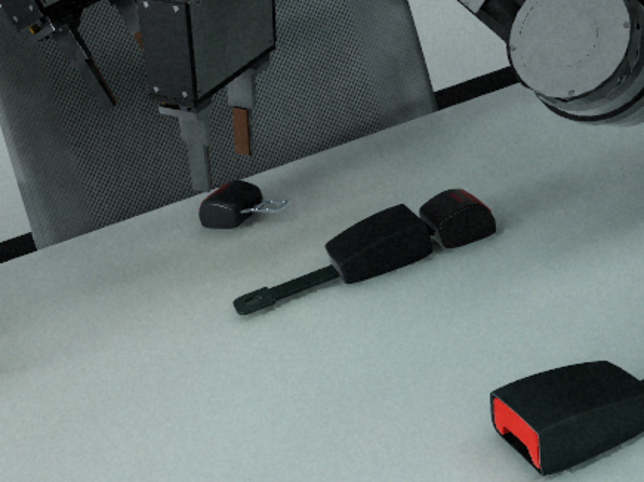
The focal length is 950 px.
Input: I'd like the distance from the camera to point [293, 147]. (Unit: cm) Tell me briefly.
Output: Around 103.4 centimeters.
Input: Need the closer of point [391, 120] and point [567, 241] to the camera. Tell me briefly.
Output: Going with point [567, 241].
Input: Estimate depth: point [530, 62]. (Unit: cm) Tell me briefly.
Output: That's 59.9 centimeters.
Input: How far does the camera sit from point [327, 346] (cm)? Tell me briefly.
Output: 65.3 centimeters.
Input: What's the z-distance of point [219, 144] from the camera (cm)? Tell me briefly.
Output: Depth: 102.3 centimeters.
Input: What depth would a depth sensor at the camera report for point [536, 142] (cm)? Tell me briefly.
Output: Point [536, 142] sits about 88.4 centimeters away.
